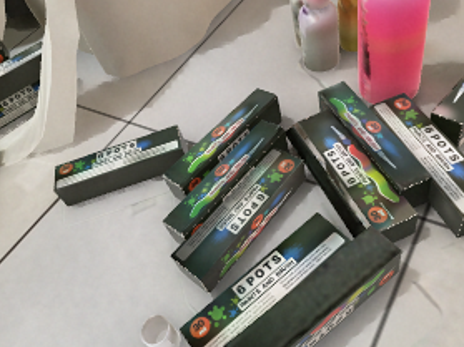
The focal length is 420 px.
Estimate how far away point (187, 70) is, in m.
0.64
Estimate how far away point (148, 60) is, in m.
0.67
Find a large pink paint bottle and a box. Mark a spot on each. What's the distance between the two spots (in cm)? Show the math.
Large pink paint bottle: at (380, 70), depth ≈ 45.8 cm
Box: at (150, 161), depth ≈ 49.3 cm
Gap in the image plane ≈ 27.6 cm
Depth gap = 49.3 - 45.8 = 3.5 cm
Distance = √(gap in the image plane² + depth gap²) = √(27.6² + 3.5²) = 27.8 cm
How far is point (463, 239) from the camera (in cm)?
37.6
